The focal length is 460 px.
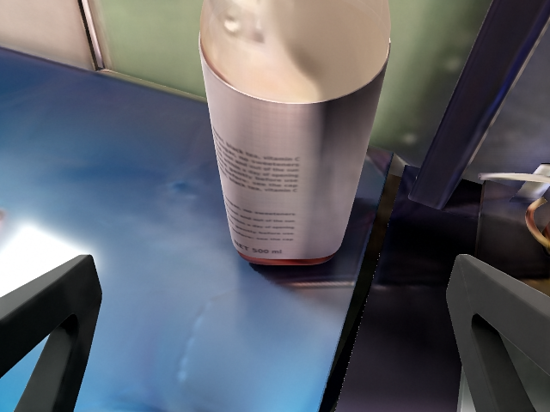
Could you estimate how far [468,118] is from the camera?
0.219 metres

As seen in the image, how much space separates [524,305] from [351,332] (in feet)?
1.375

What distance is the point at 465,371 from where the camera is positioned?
10.8cm

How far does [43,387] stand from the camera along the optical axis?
96 millimetres

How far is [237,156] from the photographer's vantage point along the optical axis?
0.171 metres

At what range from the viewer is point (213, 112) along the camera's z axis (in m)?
0.165

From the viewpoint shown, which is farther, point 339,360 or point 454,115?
point 339,360

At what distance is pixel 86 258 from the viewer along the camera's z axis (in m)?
0.108

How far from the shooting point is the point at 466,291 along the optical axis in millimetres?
107

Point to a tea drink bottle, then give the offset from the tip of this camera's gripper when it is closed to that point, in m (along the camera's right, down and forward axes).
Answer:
(282,68), offset (0.002, -0.057, 0.018)

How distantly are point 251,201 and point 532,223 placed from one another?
0.163 meters

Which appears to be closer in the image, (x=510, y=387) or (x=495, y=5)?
(x=510, y=387)

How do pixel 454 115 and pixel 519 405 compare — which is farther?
pixel 454 115

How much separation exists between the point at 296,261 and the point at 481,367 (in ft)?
0.469

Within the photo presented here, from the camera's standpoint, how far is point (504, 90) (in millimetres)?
201

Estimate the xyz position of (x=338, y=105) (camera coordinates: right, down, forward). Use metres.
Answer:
(0.020, -0.032, 0.146)

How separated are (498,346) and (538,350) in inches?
0.92

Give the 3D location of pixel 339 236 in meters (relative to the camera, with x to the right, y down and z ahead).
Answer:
(0.031, 0.015, 0.223)
